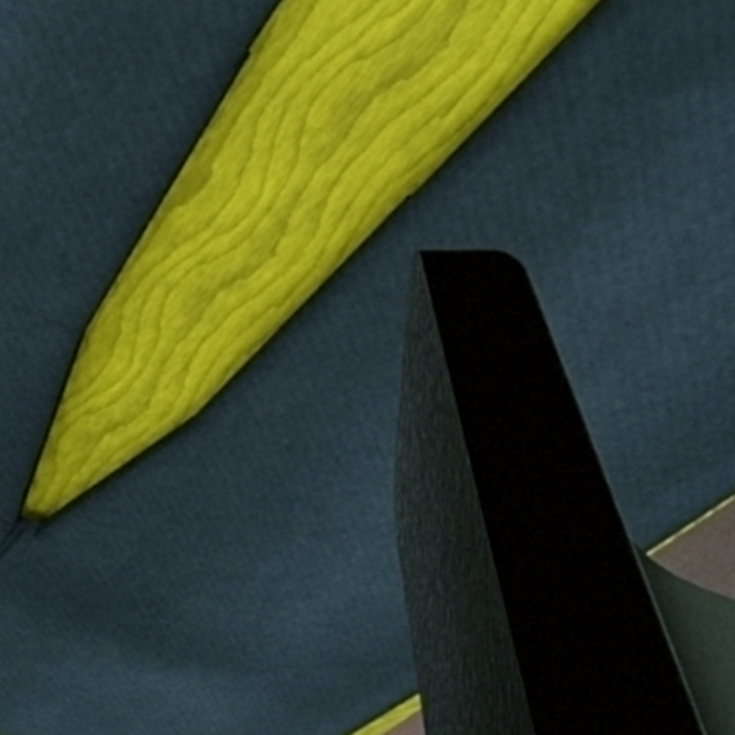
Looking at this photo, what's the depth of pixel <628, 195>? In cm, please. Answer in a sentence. Pixel <628, 195> sits about 23.4 cm away.
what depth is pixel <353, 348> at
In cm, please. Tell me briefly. Roughly 26.9 cm from the viewpoint.
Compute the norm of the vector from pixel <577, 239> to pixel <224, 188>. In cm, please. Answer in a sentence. My estimate is 7.3 cm.
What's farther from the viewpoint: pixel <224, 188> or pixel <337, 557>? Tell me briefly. Pixel <337, 557>.
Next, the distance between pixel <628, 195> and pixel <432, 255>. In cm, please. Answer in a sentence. It's about 17.6 cm.
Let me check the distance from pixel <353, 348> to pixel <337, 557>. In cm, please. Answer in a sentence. It comes to 8.8 cm.
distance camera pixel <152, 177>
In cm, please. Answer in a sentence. I'd estimate 23.0 cm.
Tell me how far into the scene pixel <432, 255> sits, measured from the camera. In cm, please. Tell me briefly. Around 6.6 cm.
